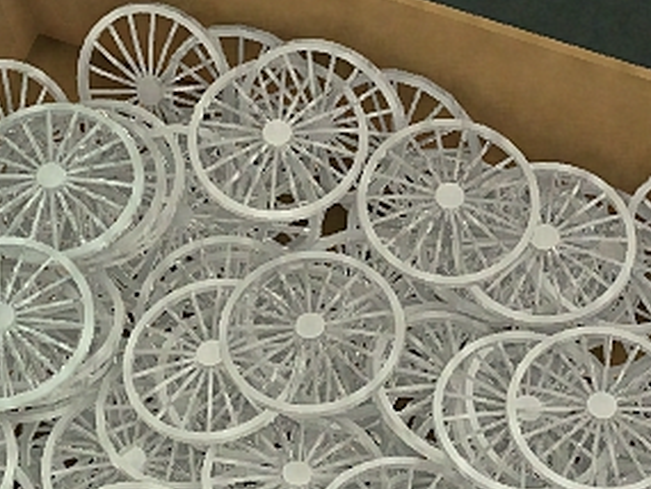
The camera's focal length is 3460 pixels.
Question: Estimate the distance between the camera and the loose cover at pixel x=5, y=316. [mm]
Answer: 954 millimeters.

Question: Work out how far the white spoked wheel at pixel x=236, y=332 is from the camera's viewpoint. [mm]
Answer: 958 millimeters.

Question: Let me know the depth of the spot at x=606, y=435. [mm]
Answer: 938 millimeters.

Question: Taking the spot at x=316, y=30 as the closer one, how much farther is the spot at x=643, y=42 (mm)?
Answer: 927 millimeters.

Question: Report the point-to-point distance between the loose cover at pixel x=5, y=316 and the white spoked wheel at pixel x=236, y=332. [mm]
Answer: 64 millimeters.

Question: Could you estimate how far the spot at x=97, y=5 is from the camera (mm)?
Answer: 1033 millimeters.

